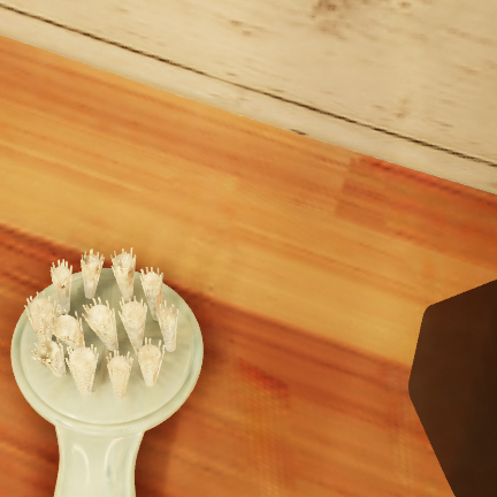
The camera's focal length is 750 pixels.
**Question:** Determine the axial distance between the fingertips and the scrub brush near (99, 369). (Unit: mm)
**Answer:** 57 mm or so.

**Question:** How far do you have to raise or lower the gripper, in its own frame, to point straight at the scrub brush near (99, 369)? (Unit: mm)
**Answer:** Go 49 mm down.

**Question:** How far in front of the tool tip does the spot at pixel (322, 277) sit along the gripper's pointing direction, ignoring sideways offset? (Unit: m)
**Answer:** Something like 0.086 m.

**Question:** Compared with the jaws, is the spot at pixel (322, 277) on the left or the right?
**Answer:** The answer is right.

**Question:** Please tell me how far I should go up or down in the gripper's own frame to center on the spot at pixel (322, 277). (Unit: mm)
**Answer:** Move the gripper 45 mm down.

